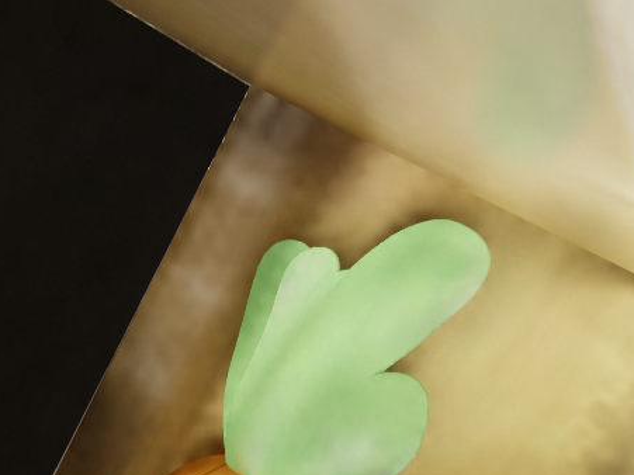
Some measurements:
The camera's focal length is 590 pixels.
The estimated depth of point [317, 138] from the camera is 0.164 meters.
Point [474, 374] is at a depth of 0.135 meters.
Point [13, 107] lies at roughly 0.126 meters from the camera.
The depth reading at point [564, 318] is 0.128 meters.
